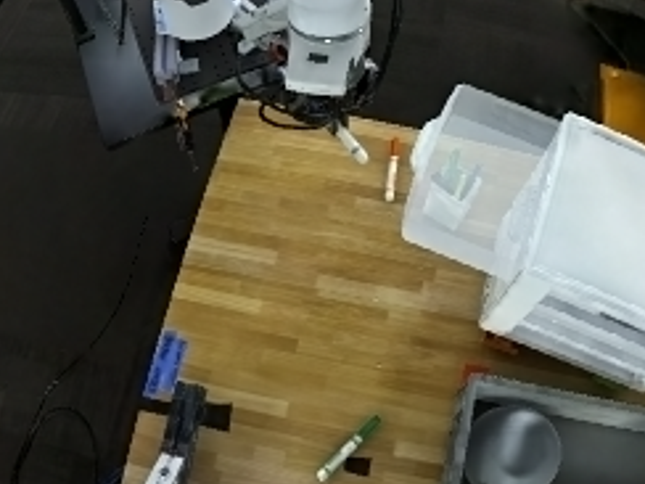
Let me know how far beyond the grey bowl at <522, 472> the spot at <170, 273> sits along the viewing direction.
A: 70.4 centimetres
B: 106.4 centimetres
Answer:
B
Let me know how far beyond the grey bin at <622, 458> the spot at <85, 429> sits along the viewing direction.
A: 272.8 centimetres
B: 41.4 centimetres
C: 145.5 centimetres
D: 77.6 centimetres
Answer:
D
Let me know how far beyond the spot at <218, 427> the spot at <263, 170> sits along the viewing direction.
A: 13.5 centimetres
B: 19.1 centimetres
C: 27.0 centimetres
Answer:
B
